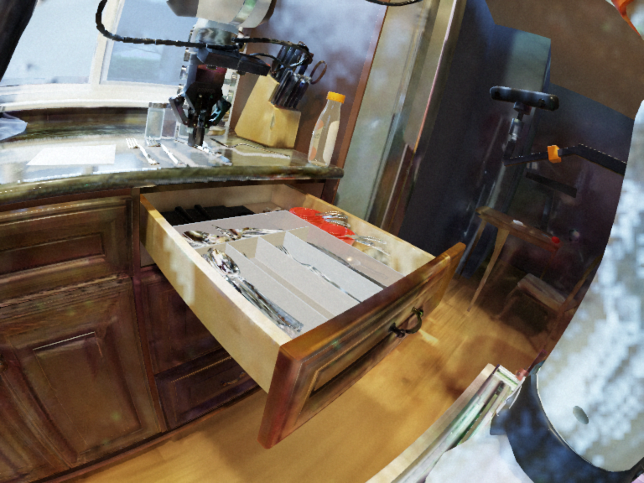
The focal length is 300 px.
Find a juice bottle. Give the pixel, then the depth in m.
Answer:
(326,135), 0.704 m

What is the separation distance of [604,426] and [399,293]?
0.272 metres

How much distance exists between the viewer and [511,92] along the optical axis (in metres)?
0.491

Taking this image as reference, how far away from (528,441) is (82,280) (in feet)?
1.970

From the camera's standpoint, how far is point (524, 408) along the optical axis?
5.61 inches

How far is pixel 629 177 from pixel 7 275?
72.3 cm

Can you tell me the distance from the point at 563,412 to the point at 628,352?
2.04 inches

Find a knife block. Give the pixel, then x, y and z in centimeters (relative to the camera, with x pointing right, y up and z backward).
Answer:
(264, 116), at (-16.1, 35.2, -79.7)

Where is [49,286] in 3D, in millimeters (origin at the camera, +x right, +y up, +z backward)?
(-445, -73, -355)

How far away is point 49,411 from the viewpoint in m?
0.409

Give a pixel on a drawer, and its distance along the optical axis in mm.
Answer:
[75, 256], 385 mm

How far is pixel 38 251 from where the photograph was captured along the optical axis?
328 mm

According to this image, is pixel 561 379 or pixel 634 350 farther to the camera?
pixel 561 379

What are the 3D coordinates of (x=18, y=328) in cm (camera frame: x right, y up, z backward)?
(-52.2, -14.9, -32.3)

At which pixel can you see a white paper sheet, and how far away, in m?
(86, 156), 0.406 m

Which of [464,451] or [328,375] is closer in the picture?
[464,451]

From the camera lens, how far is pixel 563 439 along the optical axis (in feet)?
0.348

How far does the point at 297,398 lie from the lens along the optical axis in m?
0.252

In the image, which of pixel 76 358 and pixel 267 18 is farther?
pixel 76 358

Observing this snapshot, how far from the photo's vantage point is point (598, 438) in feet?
0.287

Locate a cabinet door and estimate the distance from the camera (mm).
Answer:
[101, 400], 517 mm

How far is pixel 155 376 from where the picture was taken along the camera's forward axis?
2.058ft
